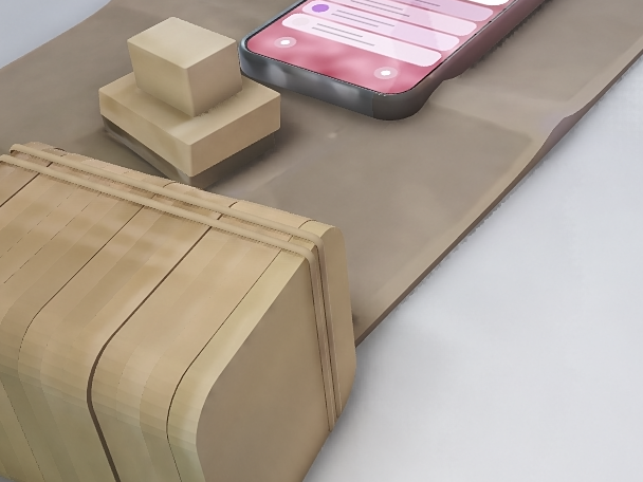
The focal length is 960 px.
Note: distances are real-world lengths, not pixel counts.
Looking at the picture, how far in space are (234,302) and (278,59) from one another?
17.2cm

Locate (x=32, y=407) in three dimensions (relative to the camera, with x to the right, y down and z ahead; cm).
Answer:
(-5.5, 3.2, 18.4)

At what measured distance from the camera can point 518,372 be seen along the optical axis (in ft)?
0.77

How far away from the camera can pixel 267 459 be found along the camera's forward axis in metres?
0.19

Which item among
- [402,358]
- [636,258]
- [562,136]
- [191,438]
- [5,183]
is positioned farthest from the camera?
[562,136]

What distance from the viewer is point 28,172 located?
0.21 m

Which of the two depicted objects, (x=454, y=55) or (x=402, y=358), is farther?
(x=454, y=55)

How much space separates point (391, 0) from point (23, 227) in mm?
207

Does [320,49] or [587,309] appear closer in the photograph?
[587,309]

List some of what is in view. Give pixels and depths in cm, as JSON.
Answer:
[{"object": "tan rectangular block", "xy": [173, 63], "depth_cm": 28.4}]

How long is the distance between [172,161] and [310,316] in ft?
0.36

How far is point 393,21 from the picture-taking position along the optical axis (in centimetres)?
35.1

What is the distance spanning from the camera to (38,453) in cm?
19.5

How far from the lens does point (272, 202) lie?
11.33 inches

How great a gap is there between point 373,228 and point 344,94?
0.06 meters

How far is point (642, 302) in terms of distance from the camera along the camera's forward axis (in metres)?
0.25

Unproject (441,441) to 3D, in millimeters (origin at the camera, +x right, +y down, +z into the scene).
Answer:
(28, 46, 220)

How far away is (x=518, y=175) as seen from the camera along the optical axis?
0.29m
